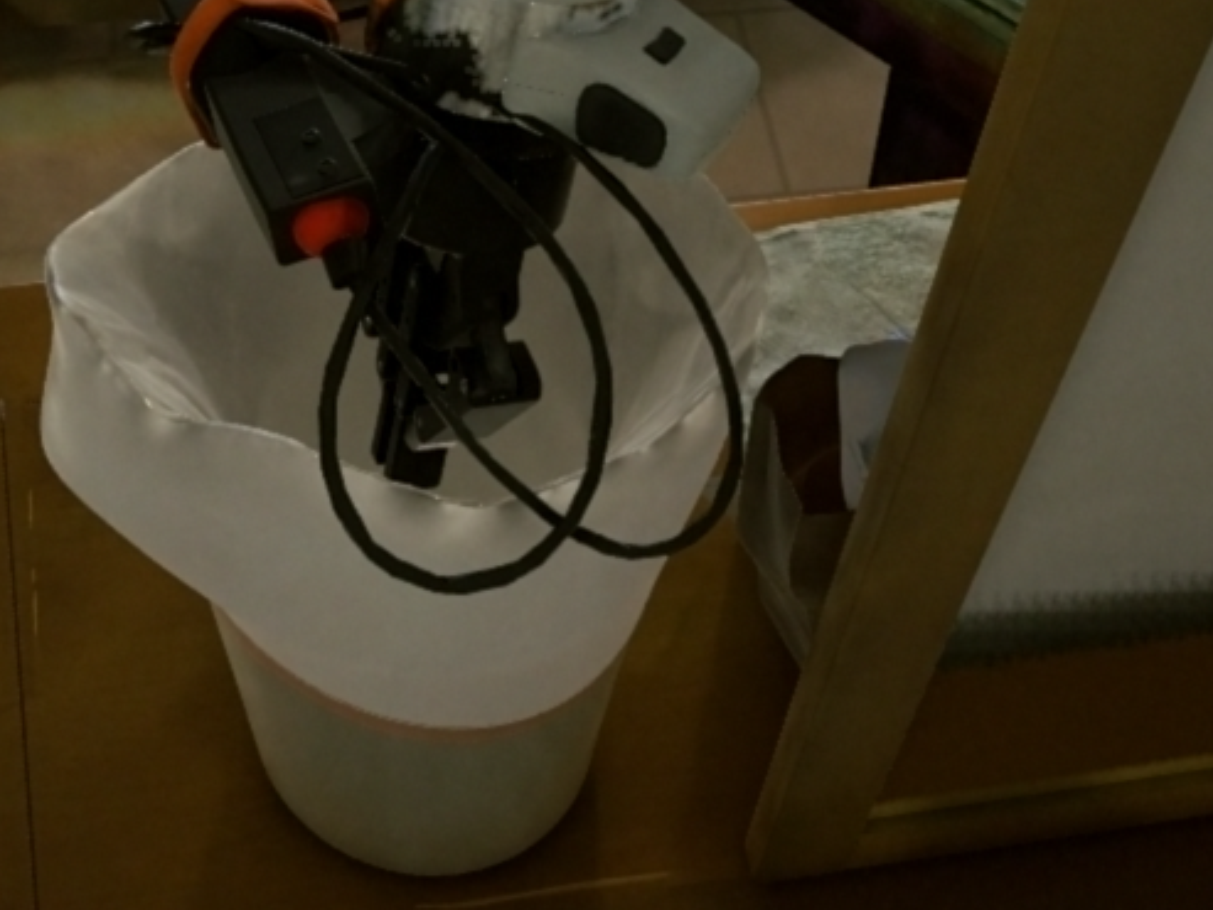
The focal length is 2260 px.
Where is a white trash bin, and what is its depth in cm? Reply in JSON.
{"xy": [375, 778], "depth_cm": 92.5}
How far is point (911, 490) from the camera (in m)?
0.725
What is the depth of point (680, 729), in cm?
106.4
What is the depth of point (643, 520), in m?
0.798
